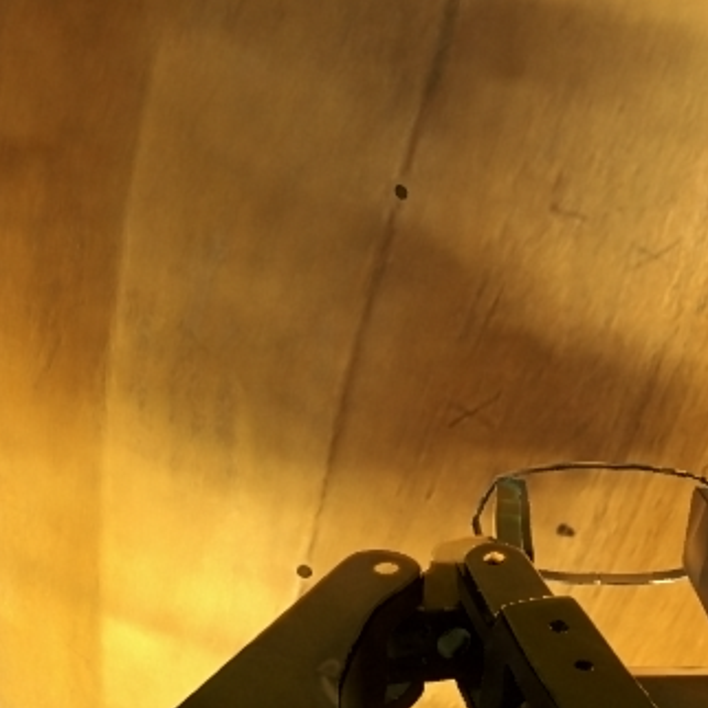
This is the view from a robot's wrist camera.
[request] In 3D, how far are the fingertips from the point at x=552, y=487? Measure in cm. Just the number.
[reply] 4.8
